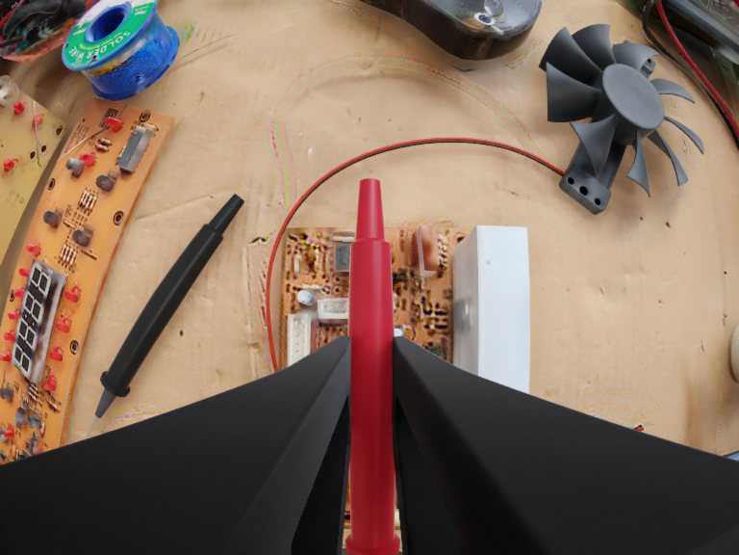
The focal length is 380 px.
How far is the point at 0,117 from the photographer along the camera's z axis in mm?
120

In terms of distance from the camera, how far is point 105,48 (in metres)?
0.12

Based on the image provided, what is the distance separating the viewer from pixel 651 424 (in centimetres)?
12.7

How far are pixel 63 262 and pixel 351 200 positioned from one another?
0.440 ft

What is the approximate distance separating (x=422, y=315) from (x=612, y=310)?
8.1 cm

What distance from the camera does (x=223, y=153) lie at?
143 mm

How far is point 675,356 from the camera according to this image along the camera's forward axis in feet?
0.43

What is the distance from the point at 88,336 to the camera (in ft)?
0.43

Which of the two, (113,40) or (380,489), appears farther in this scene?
(113,40)

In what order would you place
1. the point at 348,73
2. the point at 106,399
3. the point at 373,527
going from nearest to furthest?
the point at 373,527
the point at 106,399
the point at 348,73

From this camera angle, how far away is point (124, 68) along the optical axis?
132 mm

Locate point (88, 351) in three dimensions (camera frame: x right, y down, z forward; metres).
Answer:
(-0.123, 0.032, 0.133)

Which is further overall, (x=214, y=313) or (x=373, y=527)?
(x=214, y=313)

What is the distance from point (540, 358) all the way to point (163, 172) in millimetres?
171

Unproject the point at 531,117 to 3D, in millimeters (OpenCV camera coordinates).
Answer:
(70, -69, 145)

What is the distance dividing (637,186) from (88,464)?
0.19 m

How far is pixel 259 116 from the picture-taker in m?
0.14
